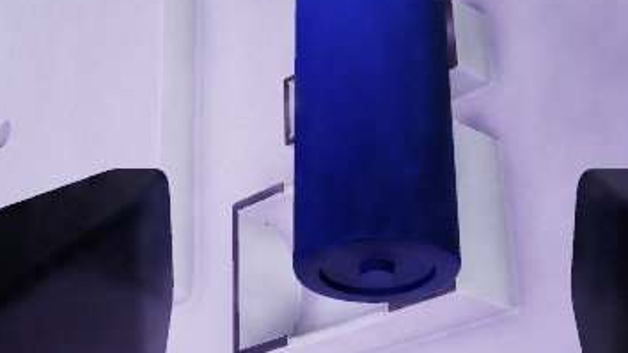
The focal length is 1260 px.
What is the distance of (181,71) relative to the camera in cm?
36.2

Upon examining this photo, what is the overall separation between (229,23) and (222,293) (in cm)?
8.0

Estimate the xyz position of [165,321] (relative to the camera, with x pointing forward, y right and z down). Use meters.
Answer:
(0.090, -0.010, 0.010)

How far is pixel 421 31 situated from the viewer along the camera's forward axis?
4.46 inches

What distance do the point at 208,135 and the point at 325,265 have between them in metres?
0.25

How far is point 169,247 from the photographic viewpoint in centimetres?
9.1

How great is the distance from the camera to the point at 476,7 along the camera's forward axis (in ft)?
0.96

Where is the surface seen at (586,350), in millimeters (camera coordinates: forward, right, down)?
(88, 19, 12)

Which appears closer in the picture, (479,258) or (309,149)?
(309,149)

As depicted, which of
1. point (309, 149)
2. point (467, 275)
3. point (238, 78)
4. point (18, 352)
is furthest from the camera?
point (238, 78)

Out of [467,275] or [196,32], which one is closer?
[467,275]

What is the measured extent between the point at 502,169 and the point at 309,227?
0.563 ft

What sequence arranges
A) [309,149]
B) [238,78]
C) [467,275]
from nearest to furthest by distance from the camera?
[309,149] → [467,275] → [238,78]

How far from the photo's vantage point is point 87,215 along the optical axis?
0.07 meters

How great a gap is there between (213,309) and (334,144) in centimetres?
23.0

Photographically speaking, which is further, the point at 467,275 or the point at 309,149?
the point at 467,275

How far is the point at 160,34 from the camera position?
0.36m

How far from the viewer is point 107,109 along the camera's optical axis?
0.37 meters

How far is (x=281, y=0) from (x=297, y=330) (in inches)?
3.79

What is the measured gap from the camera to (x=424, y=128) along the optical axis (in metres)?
0.11

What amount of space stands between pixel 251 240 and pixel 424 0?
19.1 centimetres

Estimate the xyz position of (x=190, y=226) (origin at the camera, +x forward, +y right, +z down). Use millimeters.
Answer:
(346, -34, 14)

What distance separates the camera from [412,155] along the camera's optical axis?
107 mm
